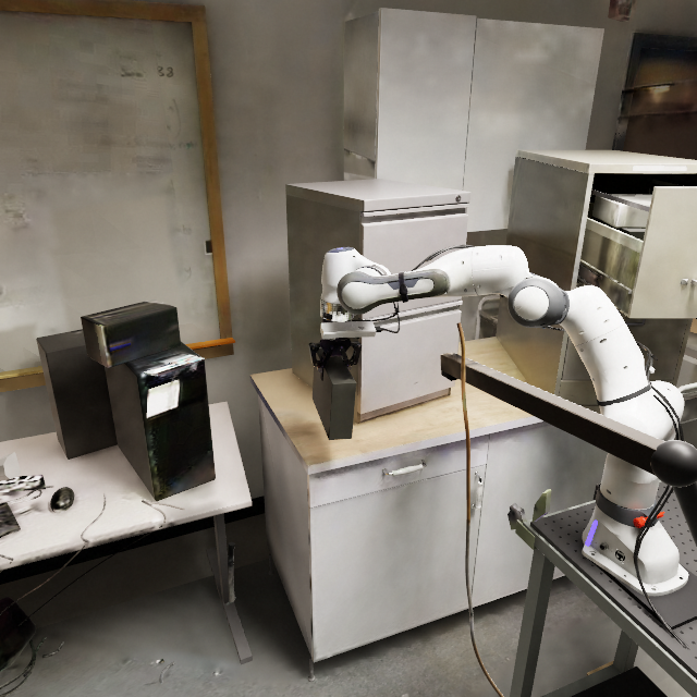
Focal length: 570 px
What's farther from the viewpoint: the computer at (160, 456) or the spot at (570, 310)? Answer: computer at (160, 456)
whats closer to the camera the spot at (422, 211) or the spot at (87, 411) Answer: spot at (422, 211)
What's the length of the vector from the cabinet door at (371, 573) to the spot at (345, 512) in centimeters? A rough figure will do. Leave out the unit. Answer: 28
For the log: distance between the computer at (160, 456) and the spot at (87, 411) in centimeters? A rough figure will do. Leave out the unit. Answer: 42
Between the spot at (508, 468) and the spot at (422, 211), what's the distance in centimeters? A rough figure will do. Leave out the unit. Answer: 89
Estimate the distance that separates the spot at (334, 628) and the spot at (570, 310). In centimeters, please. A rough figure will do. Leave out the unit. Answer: 129
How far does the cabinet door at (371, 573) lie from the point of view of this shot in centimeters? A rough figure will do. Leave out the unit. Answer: 182
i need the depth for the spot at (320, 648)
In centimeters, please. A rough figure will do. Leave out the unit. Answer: 185
